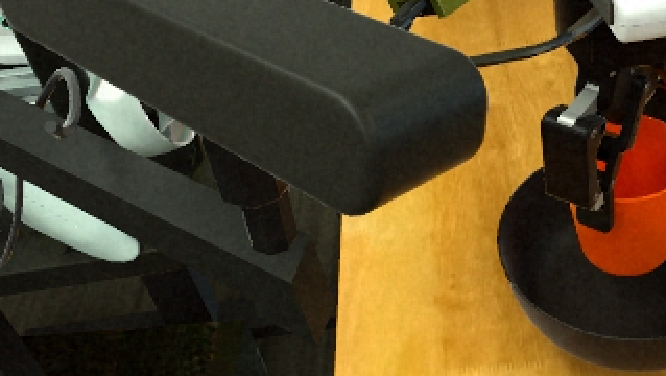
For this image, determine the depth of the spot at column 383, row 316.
About 71.3 cm from the camera.
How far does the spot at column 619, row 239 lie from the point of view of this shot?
Somewhere near 60.2 cm.
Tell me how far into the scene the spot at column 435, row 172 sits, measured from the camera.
It's about 23.4 cm away.
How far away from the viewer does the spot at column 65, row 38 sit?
It's 29.9 cm away.
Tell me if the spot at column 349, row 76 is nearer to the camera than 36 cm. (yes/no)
yes
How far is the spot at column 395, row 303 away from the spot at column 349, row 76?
About 50.8 cm.
